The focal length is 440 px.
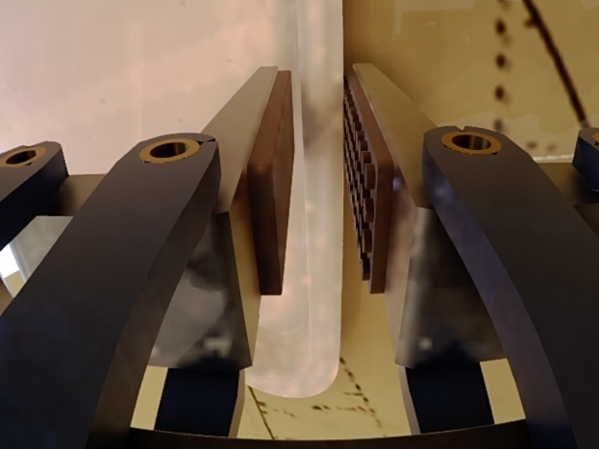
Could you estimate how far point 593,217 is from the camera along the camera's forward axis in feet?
0.125

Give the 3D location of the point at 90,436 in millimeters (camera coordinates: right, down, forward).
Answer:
(-9, 9, 15)

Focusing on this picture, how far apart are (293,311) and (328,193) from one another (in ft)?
0.219

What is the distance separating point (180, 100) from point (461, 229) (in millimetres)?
119

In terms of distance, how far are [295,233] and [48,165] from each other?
3.82 inches

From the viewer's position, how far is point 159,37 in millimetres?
123

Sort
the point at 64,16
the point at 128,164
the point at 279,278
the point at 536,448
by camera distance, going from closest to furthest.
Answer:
the point at 536,448 → the point at 128,164 → the point at 279,278 → the point at 64,16

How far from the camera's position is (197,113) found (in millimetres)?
130

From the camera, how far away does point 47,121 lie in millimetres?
182

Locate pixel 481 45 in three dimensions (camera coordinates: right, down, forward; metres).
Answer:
(0.040, -0.038, 0.084)

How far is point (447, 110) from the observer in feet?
0.312

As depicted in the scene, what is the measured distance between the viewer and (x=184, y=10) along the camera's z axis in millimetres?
113

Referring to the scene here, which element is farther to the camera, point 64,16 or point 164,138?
point 64,16

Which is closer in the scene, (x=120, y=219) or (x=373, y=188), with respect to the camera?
(x=120, y=219)

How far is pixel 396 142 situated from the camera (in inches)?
2.05

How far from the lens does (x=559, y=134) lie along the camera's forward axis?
0.276ft

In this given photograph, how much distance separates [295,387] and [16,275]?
1.060 feet

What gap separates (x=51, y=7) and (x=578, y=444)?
196mm

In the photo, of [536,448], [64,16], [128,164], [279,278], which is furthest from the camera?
[64,16]

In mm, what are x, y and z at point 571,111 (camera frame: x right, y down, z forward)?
(59, -23, 80)

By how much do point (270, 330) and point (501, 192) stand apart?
5.65 inches

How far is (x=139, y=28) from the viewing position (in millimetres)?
125

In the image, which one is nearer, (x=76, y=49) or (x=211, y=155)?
(x=211, y=155)
